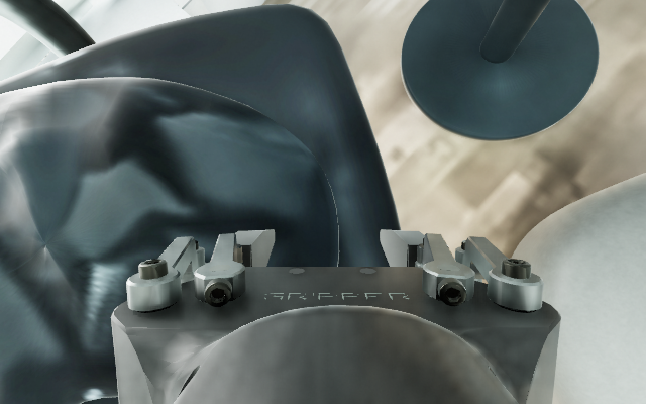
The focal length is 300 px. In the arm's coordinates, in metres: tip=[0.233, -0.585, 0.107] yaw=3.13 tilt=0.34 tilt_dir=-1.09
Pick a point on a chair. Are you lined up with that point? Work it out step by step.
Chair: at (296, 72)
Going straight down, the gripper lands at: (342, 241)
Gap right in the image: about -0.046 m
Gap up in the image: about 0.171 m
Image right, in the arm's axes = (cos(yaw), sin(yaw)) = (cos(3.13), sin(3.13)) = (-1.000, 0.012)
Image up, in the arm's axes = (-sin(yaw), cos(yaw)) = (-0.012, -1.000)
Move = gap right * image right + gap up * image up = -0.046 * (-1.000, 0.012) + 0.171 * (-0.012, -1.000) = (0.044, -0.172) m
Goal = tip + move = (0.233, -0.585) + (0.044, -0.172) = (0.277, -0.757) m
Distance to move = sqrt(0.044^2 + (-0.172)^2) = 0.178 m
Lined up (within 0.02 m)? 0.178 >= 0.02, so no
